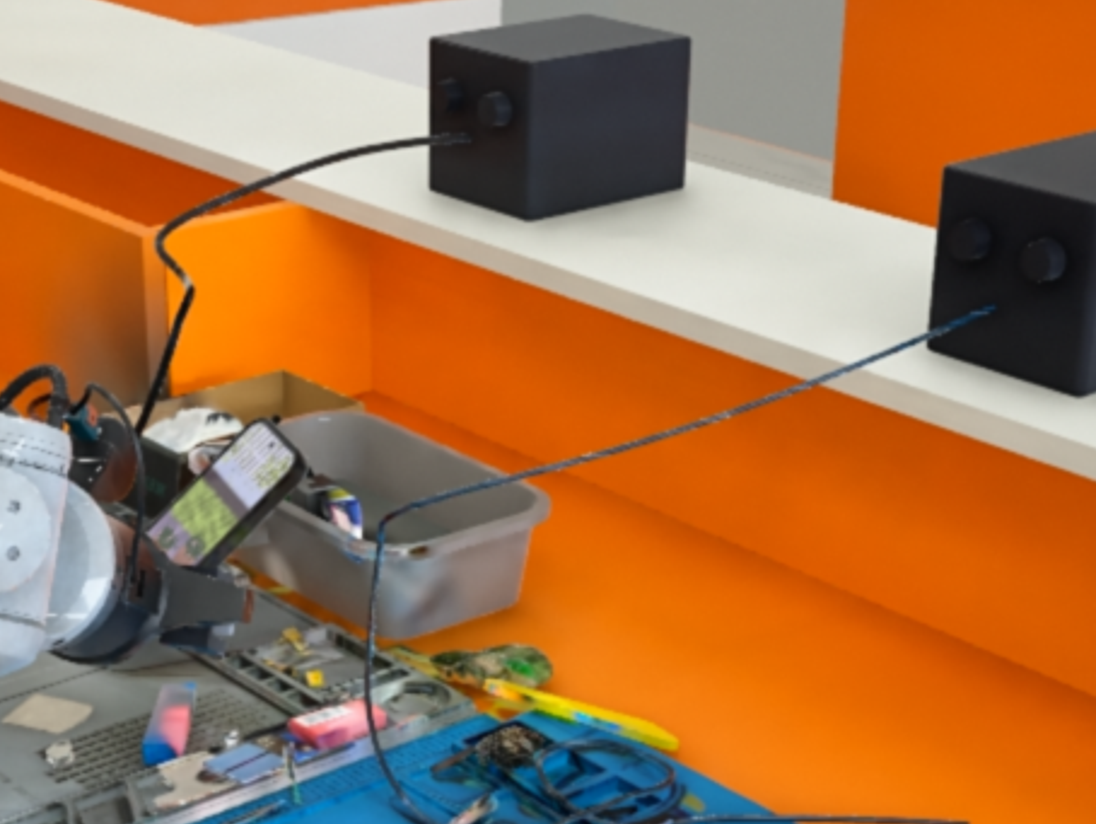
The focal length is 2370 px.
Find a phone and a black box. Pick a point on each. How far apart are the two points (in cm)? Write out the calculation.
Phone: at (235, 506), depth ≈ 135.1 cm
Black box: at (592, 88), depth ≈ 158.2 cm
Difference in the image plane ≈ 35.9 cm
Depth difference = 158.2 - 135.1 = 23.1 cm
Distance = √(difference in the image plane² + depth difference²) = √(35.9² + 23.1²) = 42.7 cm
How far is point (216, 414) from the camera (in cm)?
156.2
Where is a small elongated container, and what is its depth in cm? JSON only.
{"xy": [158, 747], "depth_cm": 123.7}
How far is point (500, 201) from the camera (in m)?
1.600
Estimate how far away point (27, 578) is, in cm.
94.3
